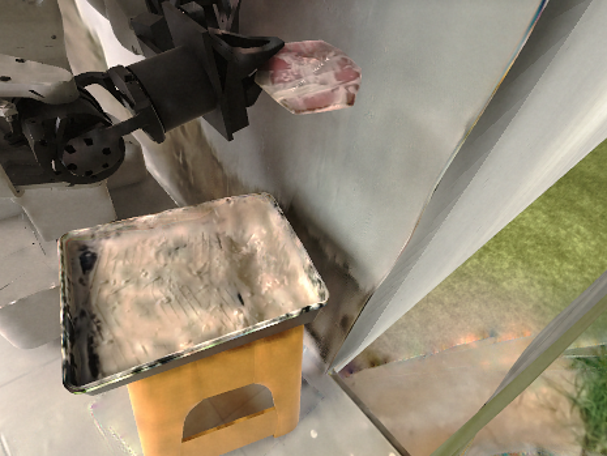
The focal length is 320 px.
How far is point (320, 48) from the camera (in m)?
0.34
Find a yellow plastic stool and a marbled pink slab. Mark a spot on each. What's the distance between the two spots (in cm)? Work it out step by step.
Yellow plastic stool: at (157, 407), depth ~ 50.1 cm
Marbled pink slab: at (313, 88), depth ~ 29.9 cm
Offset in the image plane ~ 45.5 cm
Depth offset = 50.1 - 29.9 = 20.2 cm
Straight-line distance = sqrt(offset in the image plane**2 + depth offset**2) = sqrt(45.5**2 + 20.2**2) = 49.8 cm
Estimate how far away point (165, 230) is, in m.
0.58
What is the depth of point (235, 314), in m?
0.51
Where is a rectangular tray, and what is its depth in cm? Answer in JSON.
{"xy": [266, 329], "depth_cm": 48.3}
